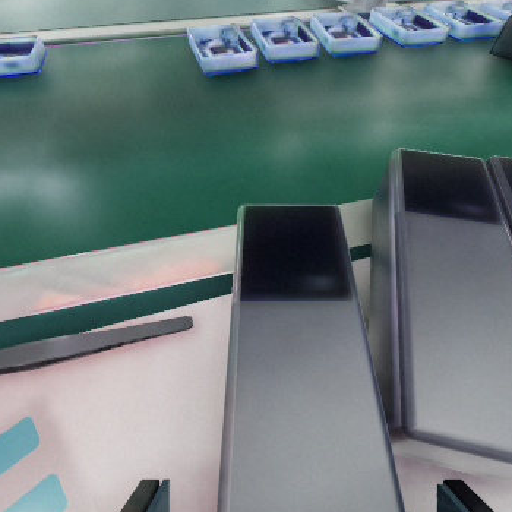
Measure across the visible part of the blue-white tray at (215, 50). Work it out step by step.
Physical size ~ 7.8 cm
Opposite edges: (194, 52), (254, 43)
Size in the image = sqrt((254 - 194)**2 + (52 - 43)**2) = 61 px
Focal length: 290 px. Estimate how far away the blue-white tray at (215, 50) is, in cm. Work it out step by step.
Depth = focal length * physical size / size in the image = 290 * 7.8 / 61 = 37.1 cm
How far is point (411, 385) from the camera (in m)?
0.099
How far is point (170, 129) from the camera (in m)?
0.294
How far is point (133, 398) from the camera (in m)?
0.136
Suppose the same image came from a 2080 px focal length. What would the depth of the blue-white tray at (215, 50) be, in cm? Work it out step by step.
Depth = focal length * physical size / size in the image = 2080 * 7.8 / 61 = 266.0 cm
